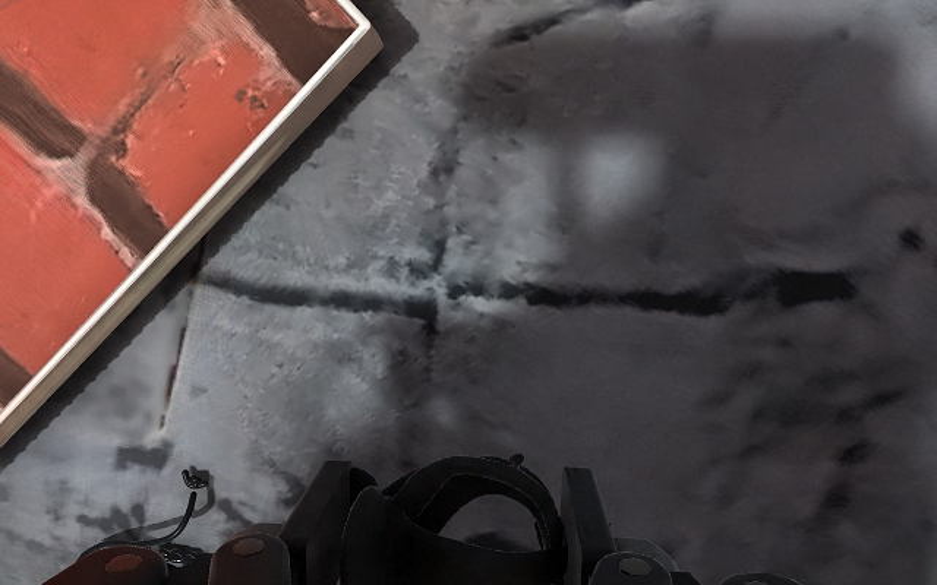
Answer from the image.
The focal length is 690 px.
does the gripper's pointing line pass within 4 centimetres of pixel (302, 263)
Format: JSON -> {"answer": false}
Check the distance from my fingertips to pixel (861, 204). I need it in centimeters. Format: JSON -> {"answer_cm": 16.5}
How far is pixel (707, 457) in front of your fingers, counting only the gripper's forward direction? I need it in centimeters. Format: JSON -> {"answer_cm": 8.3}
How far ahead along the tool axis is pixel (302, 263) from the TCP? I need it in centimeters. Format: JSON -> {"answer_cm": 8.6}
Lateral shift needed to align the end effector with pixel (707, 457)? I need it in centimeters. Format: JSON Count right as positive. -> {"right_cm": 8.4}
